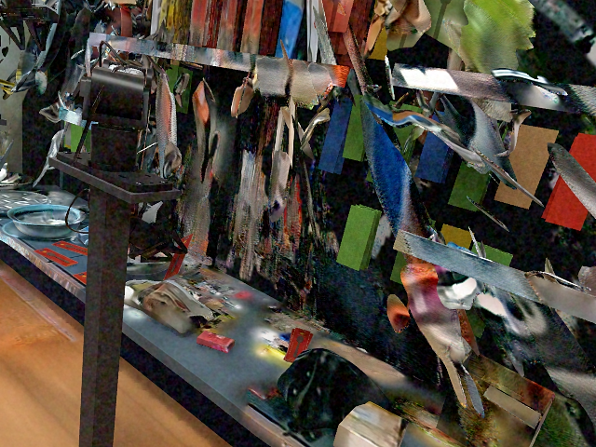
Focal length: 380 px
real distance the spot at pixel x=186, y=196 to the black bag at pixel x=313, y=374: 84 centimeters
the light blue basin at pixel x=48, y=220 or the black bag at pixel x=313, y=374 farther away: The light blue basin
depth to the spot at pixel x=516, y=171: 72 centimeters
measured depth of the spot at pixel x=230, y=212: 127 centimeters
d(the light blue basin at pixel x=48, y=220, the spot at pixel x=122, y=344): 66 centimeters
